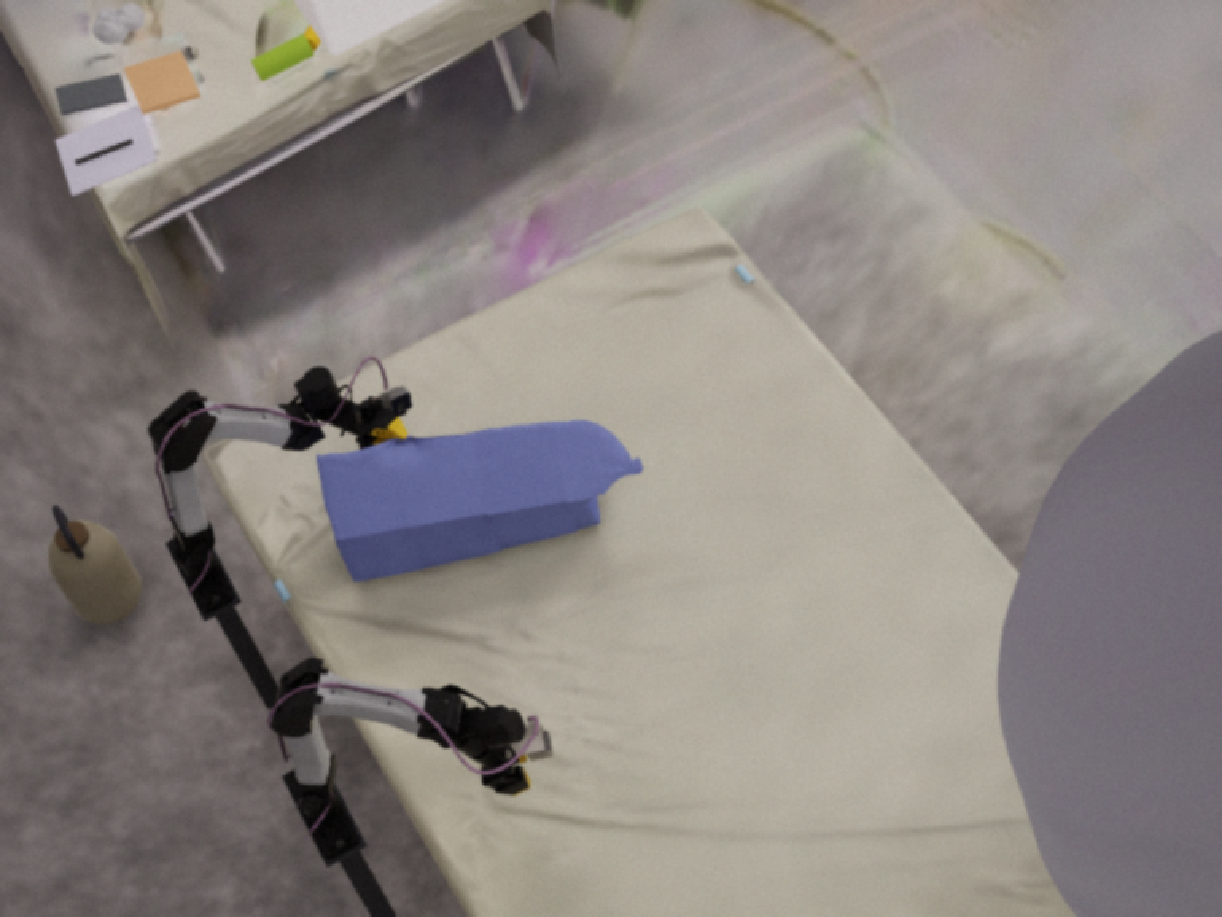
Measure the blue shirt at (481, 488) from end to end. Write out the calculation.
Real size ≈ 57.2 cm
Edge pixels: (329, 520), (630, 457)
Apparent size = √((630 − 329)² + (520 − 457)²) = 308 px
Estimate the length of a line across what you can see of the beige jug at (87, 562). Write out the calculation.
Real size ≈ 16.1 cm
Edge pixels: (55, 584), (119, 541)
Apparent size = √((119 − 55)² + (584 − 541)²) = 77 px
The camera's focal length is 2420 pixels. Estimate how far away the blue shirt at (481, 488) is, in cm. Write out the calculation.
Distance = focal length × real size ÷ apparent size = 2420 × 57.2 ÷ 308 = 449.4 cm
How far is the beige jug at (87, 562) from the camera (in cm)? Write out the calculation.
Distance = focal length × real size ÷ apparent size = 2420 × 16.1 ÷ 77 = 506.0 cm
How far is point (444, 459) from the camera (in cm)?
448.6
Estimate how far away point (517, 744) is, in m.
4.117
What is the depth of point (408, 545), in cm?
455.3
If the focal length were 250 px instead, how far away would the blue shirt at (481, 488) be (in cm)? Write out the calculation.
Distance = focal length × real size ÷ apparent size = 250 × 57.2 ÷ 308 = 46.4 cm
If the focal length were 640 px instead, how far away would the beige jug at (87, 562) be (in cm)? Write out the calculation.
Distance = focal length × real size ÷ apparent size = 640 × 16.1 ÷ 77 = 133.8 cm
